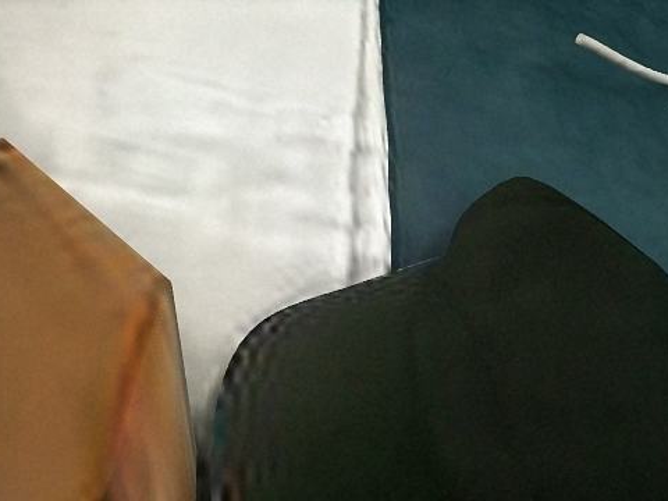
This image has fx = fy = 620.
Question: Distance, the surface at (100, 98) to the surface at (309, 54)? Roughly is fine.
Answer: 11 centimetres

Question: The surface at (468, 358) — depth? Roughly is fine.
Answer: 22 centimetres

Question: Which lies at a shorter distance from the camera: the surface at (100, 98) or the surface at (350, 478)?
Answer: The surface at (350, 478)

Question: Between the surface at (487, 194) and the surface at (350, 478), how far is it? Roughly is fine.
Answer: 13 centimetres

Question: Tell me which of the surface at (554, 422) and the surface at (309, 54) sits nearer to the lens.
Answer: The surface at (554, 422)

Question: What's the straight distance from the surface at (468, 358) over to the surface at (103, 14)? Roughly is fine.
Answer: 23 centimetres

